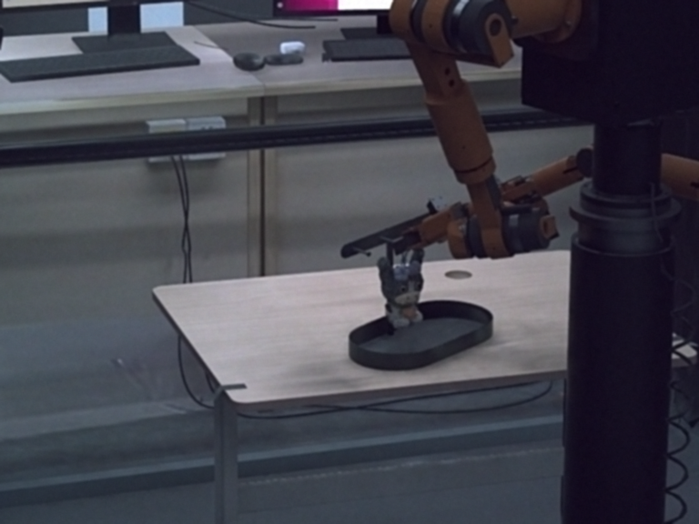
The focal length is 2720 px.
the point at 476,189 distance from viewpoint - 12.6 feet
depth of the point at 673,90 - 12.7 feet
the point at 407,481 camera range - 15.7 feet
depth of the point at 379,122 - 18.2 feet
